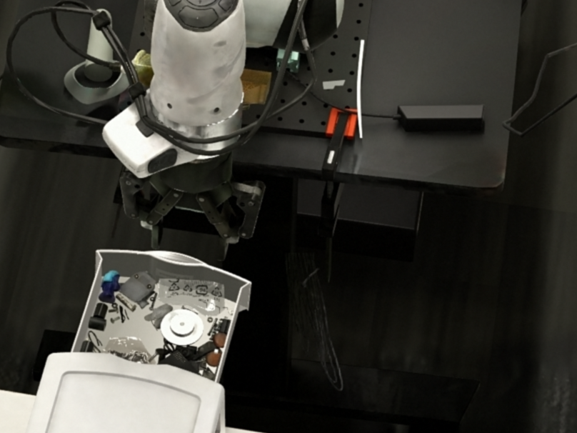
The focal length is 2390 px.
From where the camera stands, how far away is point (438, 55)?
285.3cm

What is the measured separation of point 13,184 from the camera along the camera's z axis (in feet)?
12.089

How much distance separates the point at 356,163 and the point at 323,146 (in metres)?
0.045

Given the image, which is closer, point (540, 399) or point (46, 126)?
point (46, 126)

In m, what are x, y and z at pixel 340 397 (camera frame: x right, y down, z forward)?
(0.074, 0.256, 3.377)

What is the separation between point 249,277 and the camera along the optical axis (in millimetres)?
3109

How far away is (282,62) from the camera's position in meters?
2.183

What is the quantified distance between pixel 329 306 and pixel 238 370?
296 mm

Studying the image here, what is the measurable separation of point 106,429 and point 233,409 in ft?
3.823

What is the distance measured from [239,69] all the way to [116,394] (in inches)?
14.39

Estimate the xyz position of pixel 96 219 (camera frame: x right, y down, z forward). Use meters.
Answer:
(-0.294, 0.004, 3.654)

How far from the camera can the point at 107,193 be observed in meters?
3.679

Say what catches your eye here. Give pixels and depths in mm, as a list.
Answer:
- clear plastic bag (174, 294): 2469 mm
- black hub (450, 117): 2770 mm
- grey plastic component (138, 291): 2468 mm

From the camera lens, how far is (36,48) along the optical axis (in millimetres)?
2854

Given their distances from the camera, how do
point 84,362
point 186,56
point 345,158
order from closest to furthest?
point 186,56, point 84,362, point 345,158

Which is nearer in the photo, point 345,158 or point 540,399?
point 345,158

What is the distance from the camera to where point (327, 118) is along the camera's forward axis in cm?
278.7

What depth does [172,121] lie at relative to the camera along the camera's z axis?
2219 mm
